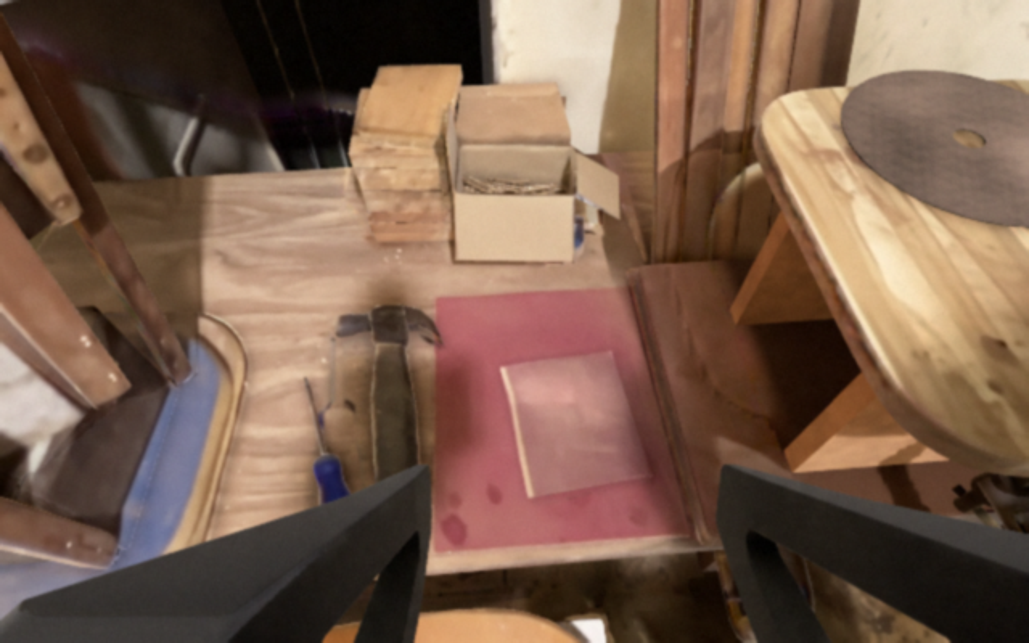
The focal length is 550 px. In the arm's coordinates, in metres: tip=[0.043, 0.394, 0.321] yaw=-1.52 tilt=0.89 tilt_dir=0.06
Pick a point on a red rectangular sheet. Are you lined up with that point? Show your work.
Red rectangular sheet: pixel (467, 513)
Going straight down, the gripper lands: below the image
Offset right in the image ≈ -0.057 m
Offset up in the image ≈ 0.108 m
Image right, in the arm's axes = (cos(yaw), sin(yaw)) = (cos(-1.52), sin(-1.52)) = (0.051, -0.999)
Image up, in the arm's axes = (-sin(yaw), cos(yaw)) = (0.999, 0.051)
Move = offset right × image right + offset up × image up = -0.057 × (0.051, -0.999) + 0.108 × (0.999, 0.051) = (0.105, 0.062) m
Goal = tip + move = (0.043, 0.394) + (0.105, 0.062) = (0.148, 0.456) m
Distance to move = √(0.105² + 0.062²) = 0.122 m
Lined up (within 0.02 m)? 0.122 ≥ 0.02, so no
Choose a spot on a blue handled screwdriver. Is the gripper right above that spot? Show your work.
Blue handled screwdriver: pixel (333, 491)
Going straight down, the gripper lands: below the image
Offset right in the image ≈ -0.170 m
Offset up in the image ≈ 0.120 m
Image right, in the arm's axes = (cos(yaw), sin(yaw)) = (cos(-1.52), sin(-1.52)) = (0.051, -0.999)
Image up, in the arm's axes = (-sin(yaw), cos(yaw)) = (0.999, 0.051)
Move = offset right × image right + offset up × image up = -0.170 × (0.051, -0.999) + 0.120 × (0.999, 0.051) = (0.111, 0.176) m
Goal = tip + move = (0.043, 0.394) + (0.111, 0.176) = (0.154, 0.570) m
Distance to move = √(0.111² + 0.176²) = 0.208 m
Lined up (within 0.02 m)? 0.208 ≥ 0.02, so no
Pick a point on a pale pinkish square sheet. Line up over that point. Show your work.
Pale pinkish square sheet: pixel (558, 397)
Going straight down, the gripper lands: below the image
Offset right in the image ≈ 0.028 m
Offset up in the image ≈ 0.220 m
Image right, in the arm's axes = (cos(yaw), sin(yaw)) = (cos(-1.52), sin(-1.52)) = (0.051, -0.999)
Image up, in the arm's axes = (-sin(yaw), cos(yaw)) = (0.999, 0.051)
Move = offset right × image right + offset up × image up = 0.028 × (0.051, -0.999) + 0.220 × (0.999, 0.051) = (0.221, -0.017) m
Goal = tip + move = (0.043, 0.394) + (0.221, -0.017) = (0.264, 0.377) m
Distance to move = √(0.221² + (-0.017)²) = 0.222 m
Lined up to begin with (within 0.02 m)? 0.222 ≥ 0.02, so no
